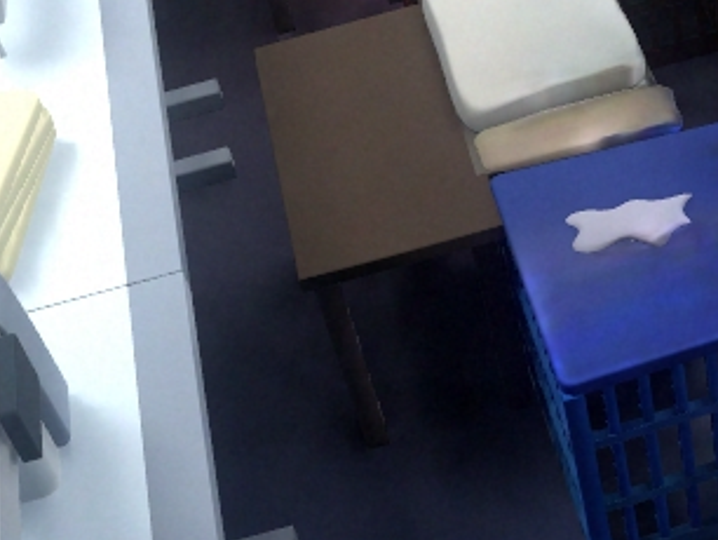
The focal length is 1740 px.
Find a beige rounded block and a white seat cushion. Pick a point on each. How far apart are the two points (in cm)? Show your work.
Beige rounded block: at (606, 111), depth ≈ 265.3 cm
White seat cushion: at (531, 31), depth ≈ 276.8 cm
Difference across the image ≈ 18.1 cm
Depth difference = 276.8 - 265.3 = 11.5 cm
Distance = √(difference across the image² + depth difference²) = √(18.1² + 11.5²) = 21.4 cm
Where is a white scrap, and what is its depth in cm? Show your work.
Pixel: (667, 217)
Opposite edges: (577, 230), (689, 218)
Size in pixels = √((689 - 577)² + (230 - 218)²) = 113 px
Real size ≈ 16.0 cm
Distance from the camera = focal length · real size / size in pixels = 1740 · 16.0 / 113 = 246.4 cm
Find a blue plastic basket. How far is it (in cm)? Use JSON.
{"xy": [695, 294], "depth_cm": 238.2}
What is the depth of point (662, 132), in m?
2.609
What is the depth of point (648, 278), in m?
2.419
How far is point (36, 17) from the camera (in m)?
2.579
